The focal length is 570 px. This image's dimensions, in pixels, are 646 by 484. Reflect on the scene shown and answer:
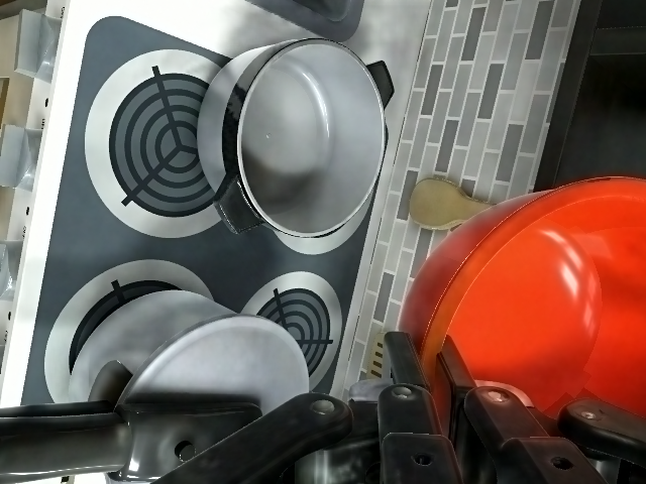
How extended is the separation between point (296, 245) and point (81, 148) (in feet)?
0.584

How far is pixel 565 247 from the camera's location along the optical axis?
0.699 ft

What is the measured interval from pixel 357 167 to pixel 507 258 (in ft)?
0.702

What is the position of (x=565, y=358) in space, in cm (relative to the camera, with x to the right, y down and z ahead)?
(9.6, 4.6, 22.4)

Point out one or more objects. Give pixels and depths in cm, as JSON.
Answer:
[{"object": "grey pot", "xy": [279, 170], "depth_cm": 41.3}, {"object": "wooden utensil", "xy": [444, 209], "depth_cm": 44.5}]

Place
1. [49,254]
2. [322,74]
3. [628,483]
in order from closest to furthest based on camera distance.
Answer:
[628,483]
[49,254]
[322,74]

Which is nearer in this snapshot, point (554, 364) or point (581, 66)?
point (554, 364)

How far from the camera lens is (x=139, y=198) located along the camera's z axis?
35.1 centimetres

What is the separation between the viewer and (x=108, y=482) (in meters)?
0.282

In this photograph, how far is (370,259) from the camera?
0.508m

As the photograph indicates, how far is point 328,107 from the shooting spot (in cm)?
42.4

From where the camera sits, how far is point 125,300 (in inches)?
14.16

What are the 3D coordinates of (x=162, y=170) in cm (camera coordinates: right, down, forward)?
(-10.1, -4.5, 35.7)

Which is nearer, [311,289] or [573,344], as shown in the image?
[573,344]

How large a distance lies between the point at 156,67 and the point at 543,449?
0.314 metres

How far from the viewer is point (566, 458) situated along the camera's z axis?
93 mm

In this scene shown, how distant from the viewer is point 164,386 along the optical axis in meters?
0.288

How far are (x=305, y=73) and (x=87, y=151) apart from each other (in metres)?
0.162
